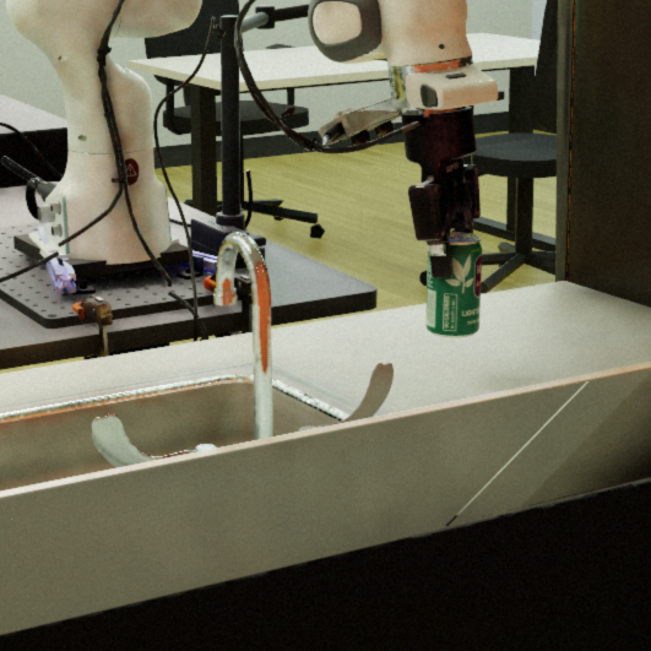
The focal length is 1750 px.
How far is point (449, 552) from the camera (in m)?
1.482
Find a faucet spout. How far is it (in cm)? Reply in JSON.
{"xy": [265, 357], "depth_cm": 147.2}
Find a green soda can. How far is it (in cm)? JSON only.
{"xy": [455, 291], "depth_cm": 182.7}
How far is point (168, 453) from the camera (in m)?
1.886
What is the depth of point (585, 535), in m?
1.552
